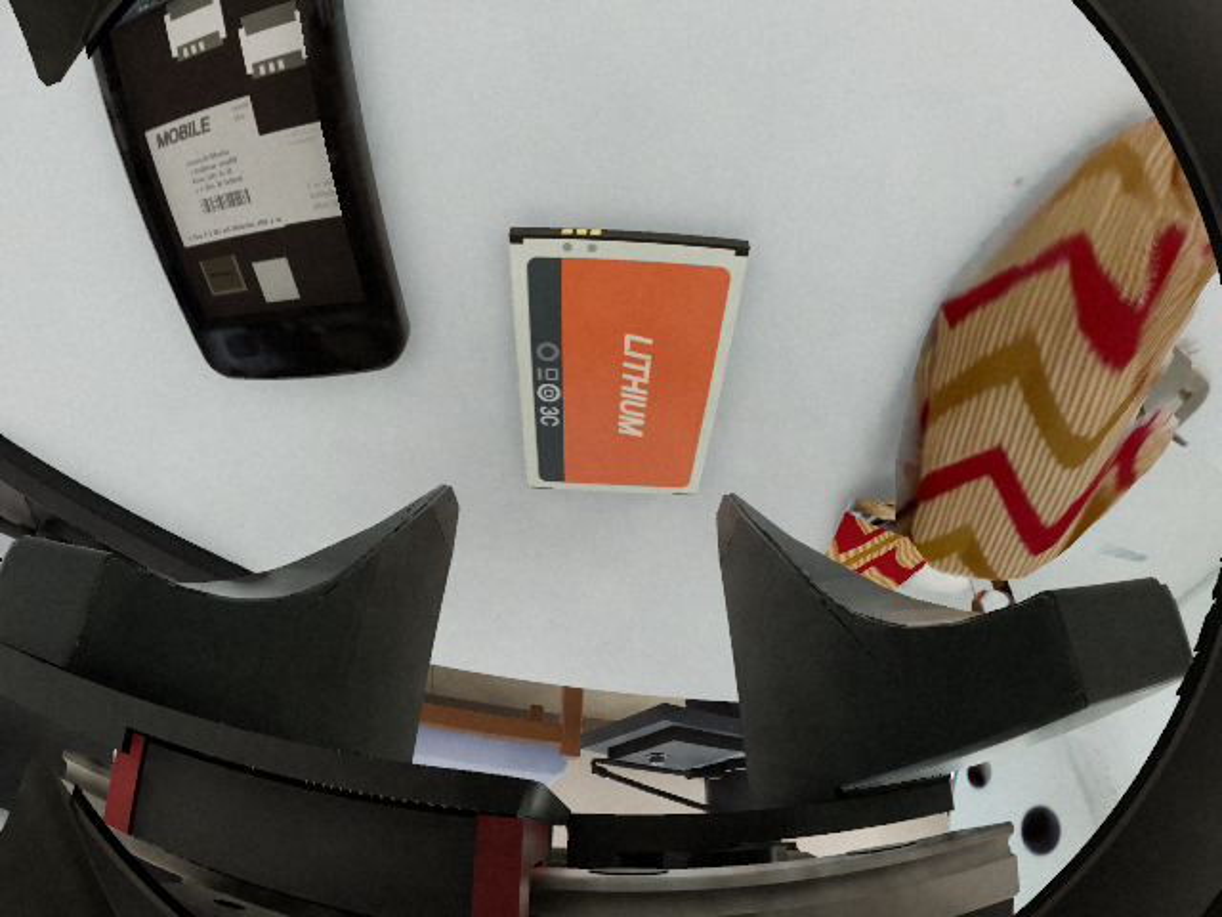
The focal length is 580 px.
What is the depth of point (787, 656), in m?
0.10
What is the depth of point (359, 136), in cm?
10.3
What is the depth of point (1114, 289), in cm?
8.9
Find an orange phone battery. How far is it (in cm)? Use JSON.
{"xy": [644, 421], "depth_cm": 16.3}
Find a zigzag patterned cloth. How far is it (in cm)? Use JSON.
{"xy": [1066, 323], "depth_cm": 9.8}
